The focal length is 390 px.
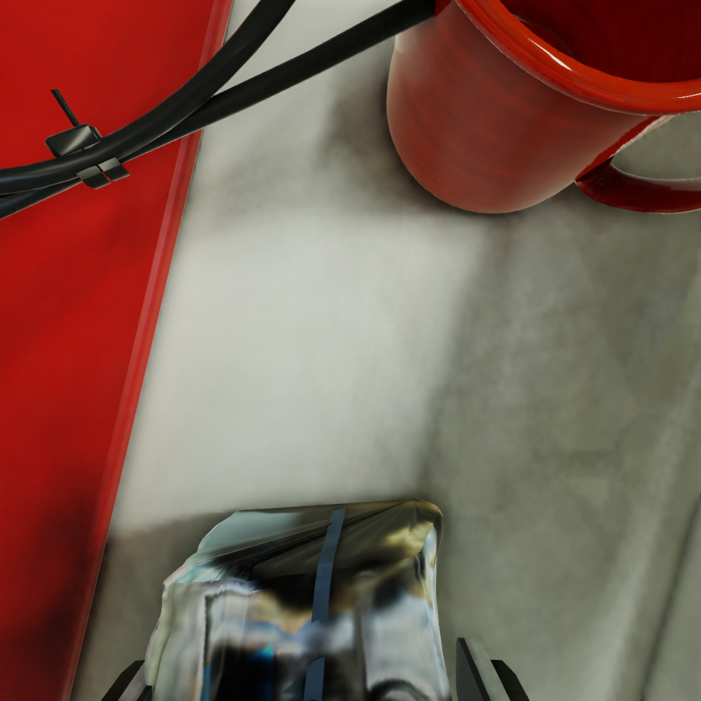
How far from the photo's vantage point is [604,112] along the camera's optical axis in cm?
8.1

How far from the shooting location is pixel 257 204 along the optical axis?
0.15m

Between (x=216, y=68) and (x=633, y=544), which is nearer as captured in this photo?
(x=216, y=68)

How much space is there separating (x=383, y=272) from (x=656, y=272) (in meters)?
0.11

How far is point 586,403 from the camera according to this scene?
157 millimetres

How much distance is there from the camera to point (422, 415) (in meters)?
0.15

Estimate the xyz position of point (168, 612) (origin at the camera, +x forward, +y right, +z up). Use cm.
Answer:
(10.8, -5.0, -7.2)

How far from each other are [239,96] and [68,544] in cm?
16.0

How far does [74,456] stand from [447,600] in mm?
152

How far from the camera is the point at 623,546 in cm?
15.9

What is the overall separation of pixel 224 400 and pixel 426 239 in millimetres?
101

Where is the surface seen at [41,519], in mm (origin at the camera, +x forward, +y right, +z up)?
(142, -112, -61)

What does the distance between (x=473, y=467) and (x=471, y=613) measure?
0.193 ft

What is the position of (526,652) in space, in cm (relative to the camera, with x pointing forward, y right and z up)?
(15.9, 7.1, -12.2)

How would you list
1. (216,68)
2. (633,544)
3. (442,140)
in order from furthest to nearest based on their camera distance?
(633,544) → (442,140) → (216,68)

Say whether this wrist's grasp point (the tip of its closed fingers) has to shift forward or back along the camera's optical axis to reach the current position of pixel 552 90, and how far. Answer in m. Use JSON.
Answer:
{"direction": "back", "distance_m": 0.059}

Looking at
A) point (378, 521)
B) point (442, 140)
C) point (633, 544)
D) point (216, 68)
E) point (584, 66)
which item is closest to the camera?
point (584, 66)

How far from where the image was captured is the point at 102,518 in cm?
14.5

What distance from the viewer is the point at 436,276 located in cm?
15.4

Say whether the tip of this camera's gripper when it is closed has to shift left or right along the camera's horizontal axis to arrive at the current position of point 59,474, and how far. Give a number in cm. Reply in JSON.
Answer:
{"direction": "left", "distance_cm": 9.5}

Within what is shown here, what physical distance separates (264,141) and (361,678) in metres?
0.18

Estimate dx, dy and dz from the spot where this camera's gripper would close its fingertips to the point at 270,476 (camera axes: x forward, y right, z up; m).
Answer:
(0.017, -0.022, 0.051)

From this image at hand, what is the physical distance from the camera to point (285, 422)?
0.15 metres

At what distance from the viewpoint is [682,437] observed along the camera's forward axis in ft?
0.52

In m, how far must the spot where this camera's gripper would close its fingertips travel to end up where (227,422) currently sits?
0.08

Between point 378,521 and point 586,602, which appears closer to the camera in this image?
point 378,521
